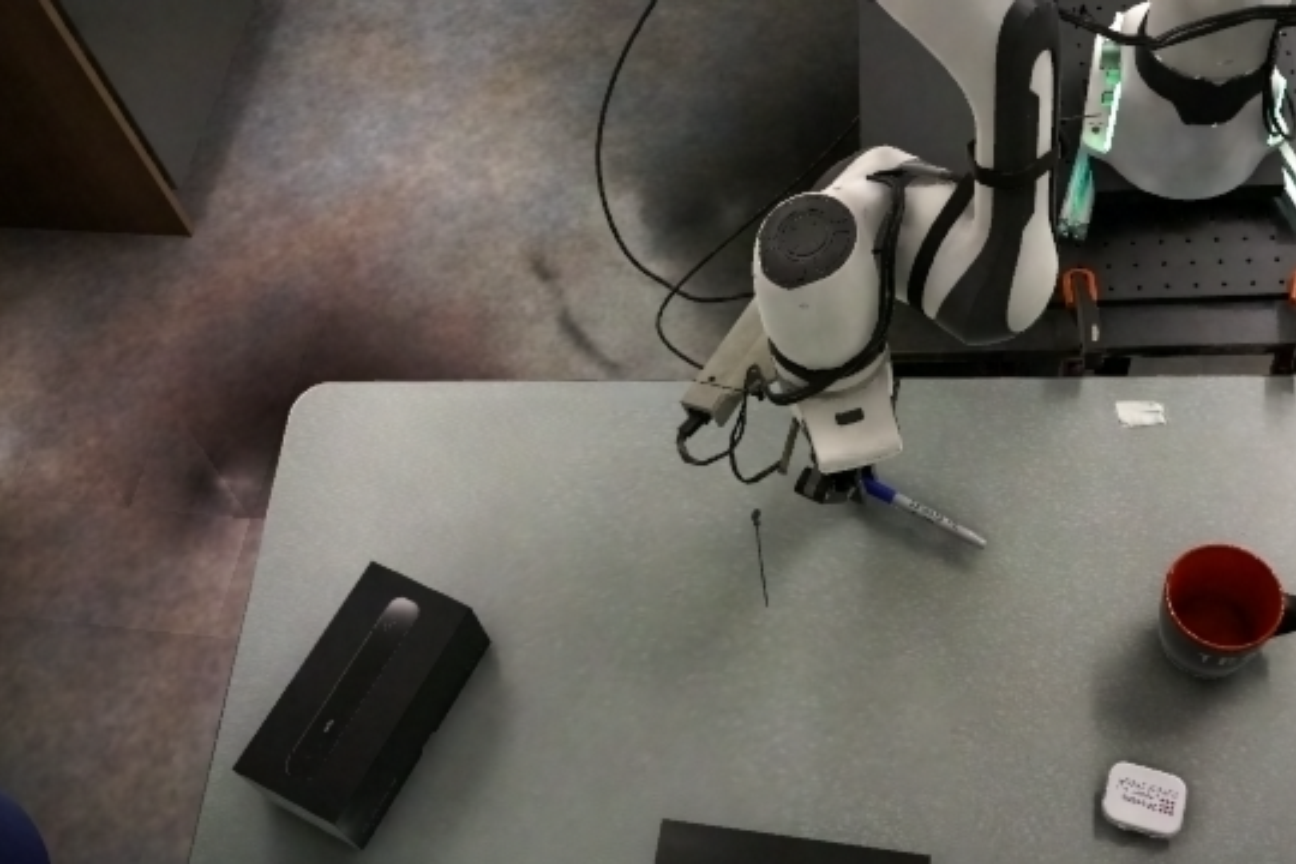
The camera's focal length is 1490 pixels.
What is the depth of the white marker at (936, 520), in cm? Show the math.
Actual size: about 8.7 cm
Endpoints: (892, 498), (984, 544)
Size in the image = sqrt((984 - 892)^2 + (544 - 498)^2) = 103 px
Distance from the camera = focal length * actual size / size in the image = 1490 * 8.7 / 103 = 125.9 cm
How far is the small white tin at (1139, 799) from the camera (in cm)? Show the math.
Actual size: about 5.9 cm
Endpoints: (1104, 789), (1182, 811)
Size in the image = sqrt((1182 - 1104)^2 + (811 - 789)^2) = 81 px
Distance from the camera = focal length * actual size / size in the image = 1490 * 5.9 / 81 = 108.5 cm
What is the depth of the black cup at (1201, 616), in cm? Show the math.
Actual size: about 10.1 cm
Endpoints: (1162, 640), (1274, 573)
Size in the image = sqrt((1274 - 1162)^2 + (640 - 573)^2) = 131 px
Distance from the camera = focal length * actual size / size in the image = 1490 * 10.1 / 131 = 114.9 cm
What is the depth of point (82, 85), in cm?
223.4
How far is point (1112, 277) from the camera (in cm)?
138.2
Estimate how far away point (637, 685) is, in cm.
125.2
